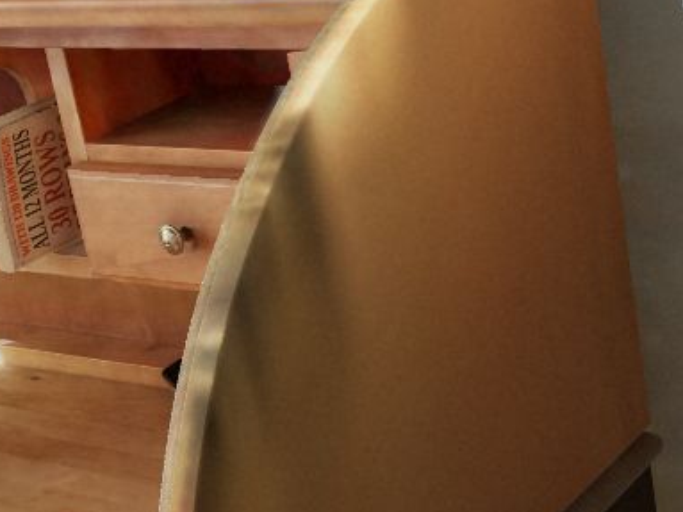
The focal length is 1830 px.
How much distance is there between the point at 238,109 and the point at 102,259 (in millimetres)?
143

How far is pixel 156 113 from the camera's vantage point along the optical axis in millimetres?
1322

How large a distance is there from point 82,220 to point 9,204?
6.1 cm

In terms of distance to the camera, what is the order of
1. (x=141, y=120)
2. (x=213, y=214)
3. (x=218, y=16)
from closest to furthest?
(x=218, y=16), (x=213, y=214), (x=141, y=120)

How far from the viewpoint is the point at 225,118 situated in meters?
1.276

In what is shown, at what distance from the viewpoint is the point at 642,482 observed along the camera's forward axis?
1283 millimetres

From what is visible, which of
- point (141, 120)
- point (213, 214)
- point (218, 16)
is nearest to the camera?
point (218, 16)

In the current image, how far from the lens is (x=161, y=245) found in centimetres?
124.4

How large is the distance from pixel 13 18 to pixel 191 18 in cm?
15.3

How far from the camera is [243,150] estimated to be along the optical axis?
3.918ft

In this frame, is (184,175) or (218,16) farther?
(184,175)

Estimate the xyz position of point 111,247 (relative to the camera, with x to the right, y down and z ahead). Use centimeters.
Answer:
(-16.0, -0.6, 127.3)

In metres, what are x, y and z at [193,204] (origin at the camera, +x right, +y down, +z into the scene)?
(-0.098, -0.034, 1.210)

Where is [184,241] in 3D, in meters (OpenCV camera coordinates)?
(-0.105, -0.010, 1.220)

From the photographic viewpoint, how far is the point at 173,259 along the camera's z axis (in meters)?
1.242

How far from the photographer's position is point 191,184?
120.5cm

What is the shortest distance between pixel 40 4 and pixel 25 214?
0.673 ft

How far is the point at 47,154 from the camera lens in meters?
1.321

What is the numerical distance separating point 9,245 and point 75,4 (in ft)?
0.766

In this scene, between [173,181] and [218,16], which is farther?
[173,181]

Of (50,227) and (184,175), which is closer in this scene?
(184,175)

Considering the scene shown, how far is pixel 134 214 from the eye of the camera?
124.7 centimetres

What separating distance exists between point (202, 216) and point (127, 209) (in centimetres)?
6.7
